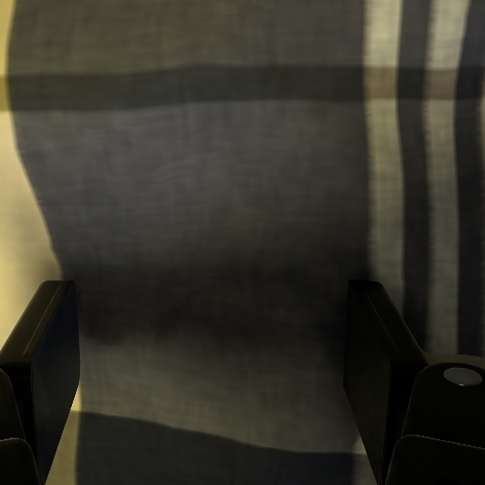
Query: tool tip to the point at (147, 396), distance please
Answer in mm. Reply in plain English.
Result: The straight-line distance between the gripper tips and the point at (147, 396) is 25 mm.
Query: How much do I need to move up or down, in my own frame, to center the gripper on the point at (92, 302), in mm? Reply in plain English.
Result: Viewed through the wrist-mounted camera, the point at (92, 302) is displaced vertically from the gripper's boresight by 2 mm up.
Query: For alignment with the point at (92, 302), is a left correction of the hand required? Return a boolean.
Result: true
